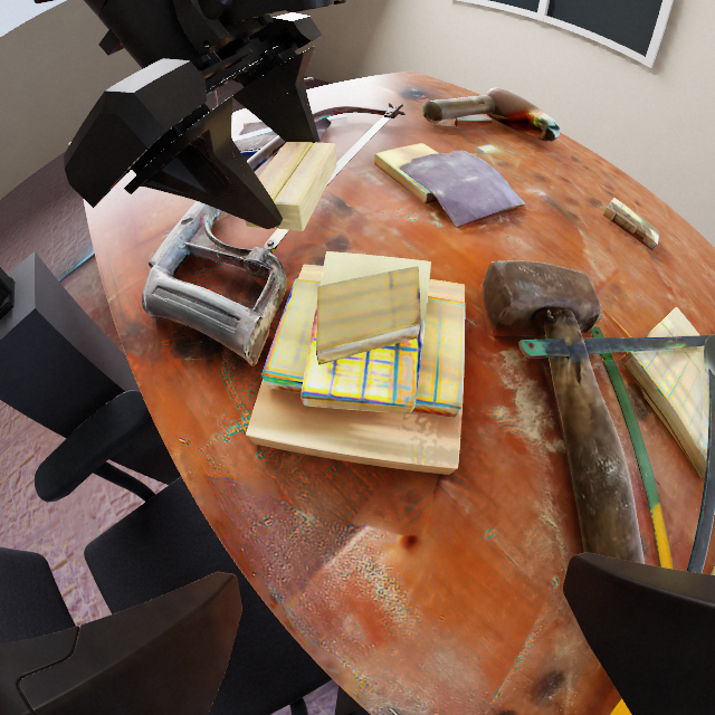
the purple sandpaper near (473, 191) ↔ point (241, 196) distance = 26.2 cm
camera-to-brown hammer near (560, 310) distance = 21.4 cm
more distant: the small pale wood block near (301, 170) or the purple sandpaper near (473, 191) = the purple sandpaper
the grey metal hacksaw near (171, 295) distance from viewpoint = 23.7 cm
further back: the pale wood offcut near (362, 307) or point (689, 247) = point (689, 247)
